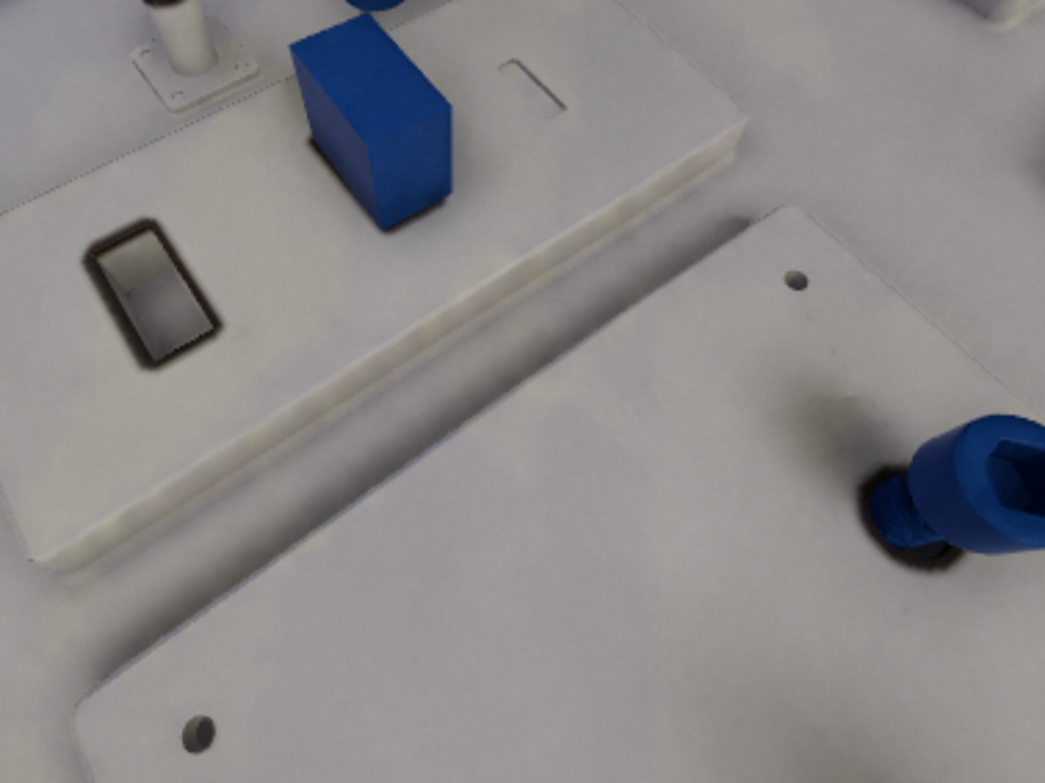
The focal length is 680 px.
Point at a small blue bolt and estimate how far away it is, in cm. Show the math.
Position in the image: (991, 513)
Endpoints: (982, 415), (982, 552)
Size in the image = 552 - 415 = 137 px
Real size ≈ 1.3 cm
Depth = focal length · real size / size in the image = 680 · 1.3 / 137 = 6.5 cm
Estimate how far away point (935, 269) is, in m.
0.11
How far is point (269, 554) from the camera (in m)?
0.09
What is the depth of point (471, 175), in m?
0.10
